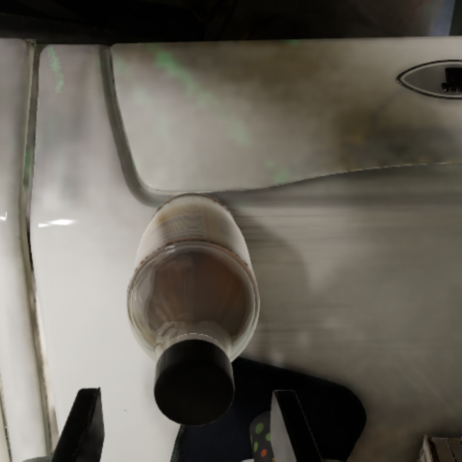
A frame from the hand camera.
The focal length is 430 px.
Operator: how far sideways is the bottle at pixel x=200, y=255 from the tool tip
Tell me briefly.
Robot: Something like 0.5 cm right.
Operator: With respect to the TCP, which is closer, the spot at pixel x=79, y=300 or the white appliance at pixel x=389, y=88? Tell me briefly.
Robot: The spot at pixel x=79, y=300, it's closer.
Operator: How far should I advance the hand so its fingertips are level with the spot at pixel x=102, y=134? Tell me briefly.
Robot: Close to 22.5 cm.
